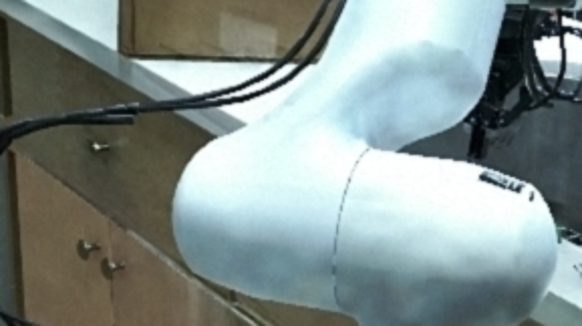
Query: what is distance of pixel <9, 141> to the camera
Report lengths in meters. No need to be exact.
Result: 1.0 m.
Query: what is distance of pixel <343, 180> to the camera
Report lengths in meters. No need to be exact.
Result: 0.9 m.
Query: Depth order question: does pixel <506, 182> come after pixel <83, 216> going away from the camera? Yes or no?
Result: No.
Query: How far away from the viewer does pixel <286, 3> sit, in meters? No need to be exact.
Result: 1.8 m.
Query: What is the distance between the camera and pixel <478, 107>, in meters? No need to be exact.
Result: 1.6 m.
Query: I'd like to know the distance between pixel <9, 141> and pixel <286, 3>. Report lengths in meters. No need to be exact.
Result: 0.9 m.
